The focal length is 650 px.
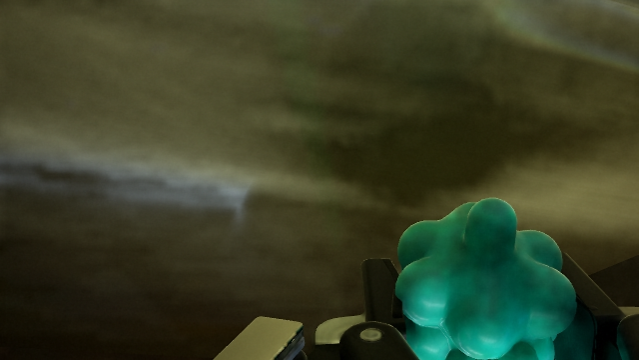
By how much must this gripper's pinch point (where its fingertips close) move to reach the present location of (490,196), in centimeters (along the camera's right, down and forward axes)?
(1.7, -2.2, 3.7)

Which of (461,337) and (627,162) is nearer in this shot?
(461,337)

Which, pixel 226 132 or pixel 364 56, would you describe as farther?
pixel 226 132

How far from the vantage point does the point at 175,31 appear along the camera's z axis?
0.130m

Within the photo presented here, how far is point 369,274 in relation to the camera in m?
0.153

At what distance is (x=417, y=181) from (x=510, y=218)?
6.5cm

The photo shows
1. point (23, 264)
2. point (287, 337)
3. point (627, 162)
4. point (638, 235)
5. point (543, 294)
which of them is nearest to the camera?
point (287, 337)

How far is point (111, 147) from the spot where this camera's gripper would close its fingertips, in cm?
10.0

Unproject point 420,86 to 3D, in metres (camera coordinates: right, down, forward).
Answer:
(0.023, -0.021, 0.148)

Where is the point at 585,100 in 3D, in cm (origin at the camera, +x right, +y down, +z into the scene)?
(6.3, -1.9, 15.4)

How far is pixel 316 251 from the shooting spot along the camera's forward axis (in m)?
0.249

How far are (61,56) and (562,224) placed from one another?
0.561 ft

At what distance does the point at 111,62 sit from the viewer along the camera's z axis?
0.455 feet

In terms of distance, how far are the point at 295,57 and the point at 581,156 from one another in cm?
9.1

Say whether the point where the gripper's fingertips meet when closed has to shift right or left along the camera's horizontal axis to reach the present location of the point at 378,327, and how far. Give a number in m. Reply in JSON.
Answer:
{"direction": "left", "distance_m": 0.026}

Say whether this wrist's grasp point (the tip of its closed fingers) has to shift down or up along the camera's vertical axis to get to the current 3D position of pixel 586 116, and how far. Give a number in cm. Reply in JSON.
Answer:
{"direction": "up", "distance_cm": 4.3}

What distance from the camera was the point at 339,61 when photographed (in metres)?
0.139

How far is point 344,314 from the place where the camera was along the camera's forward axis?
0.338m

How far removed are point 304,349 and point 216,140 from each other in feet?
0.914

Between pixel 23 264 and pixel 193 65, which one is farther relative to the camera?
pixel 23 264

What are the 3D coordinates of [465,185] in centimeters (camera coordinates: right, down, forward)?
(4.4, 0.2, 19.7)

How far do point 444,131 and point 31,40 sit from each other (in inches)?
3.89

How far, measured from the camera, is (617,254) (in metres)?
0.256

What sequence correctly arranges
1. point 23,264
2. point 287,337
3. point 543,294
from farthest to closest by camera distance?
point 23,264, point 543,294, point 287,337

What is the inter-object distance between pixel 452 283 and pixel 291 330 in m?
0.039

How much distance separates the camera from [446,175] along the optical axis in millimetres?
190

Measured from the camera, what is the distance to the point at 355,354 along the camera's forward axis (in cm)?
11.4
